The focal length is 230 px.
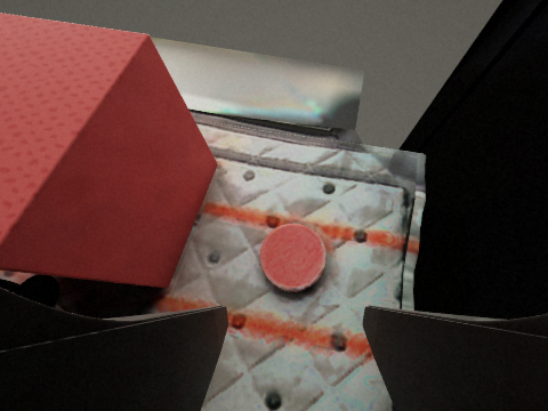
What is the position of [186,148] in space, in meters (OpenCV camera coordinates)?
(-0.051, -0.034, 0.145)

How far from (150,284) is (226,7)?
0.27 m

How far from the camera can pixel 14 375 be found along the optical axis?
0.03 m

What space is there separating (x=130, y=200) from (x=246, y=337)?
3.97 inches

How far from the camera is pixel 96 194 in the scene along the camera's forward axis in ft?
0.31

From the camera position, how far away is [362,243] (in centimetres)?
15.8

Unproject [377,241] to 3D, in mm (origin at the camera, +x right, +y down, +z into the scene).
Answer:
(75, 25, 158)

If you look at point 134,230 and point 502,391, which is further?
point 134,230

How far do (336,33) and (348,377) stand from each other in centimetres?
29.1

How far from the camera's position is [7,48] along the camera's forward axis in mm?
102

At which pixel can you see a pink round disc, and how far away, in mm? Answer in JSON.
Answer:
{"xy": [289, 270], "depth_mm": 148}

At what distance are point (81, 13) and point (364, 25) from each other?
1.091 ft

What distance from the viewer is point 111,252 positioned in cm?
10.6

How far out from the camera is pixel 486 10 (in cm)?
17.9

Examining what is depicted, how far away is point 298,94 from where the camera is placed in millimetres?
246

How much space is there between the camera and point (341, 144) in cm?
19.1

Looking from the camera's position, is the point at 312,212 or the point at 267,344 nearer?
the point at 267,344

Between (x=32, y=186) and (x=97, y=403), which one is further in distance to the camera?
(x=32, y=186)
